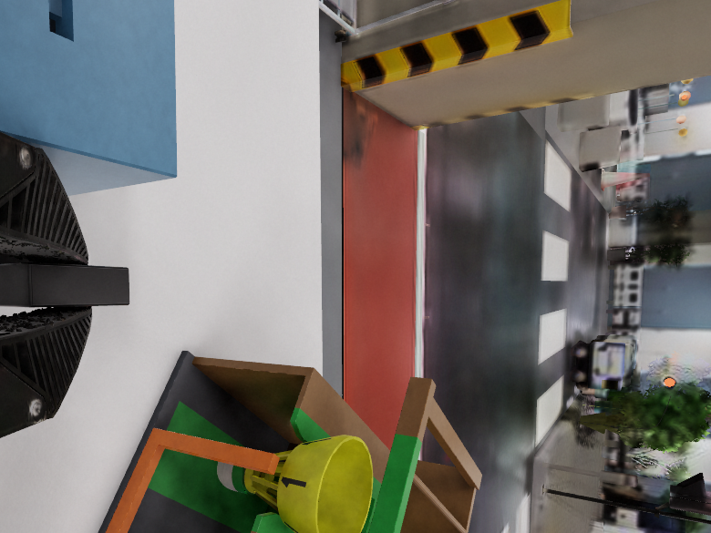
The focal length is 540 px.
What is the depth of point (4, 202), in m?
0.134
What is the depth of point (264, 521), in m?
0.289
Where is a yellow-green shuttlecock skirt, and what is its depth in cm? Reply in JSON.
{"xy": [305, 500], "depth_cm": 27.7}
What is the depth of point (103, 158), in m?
0.197
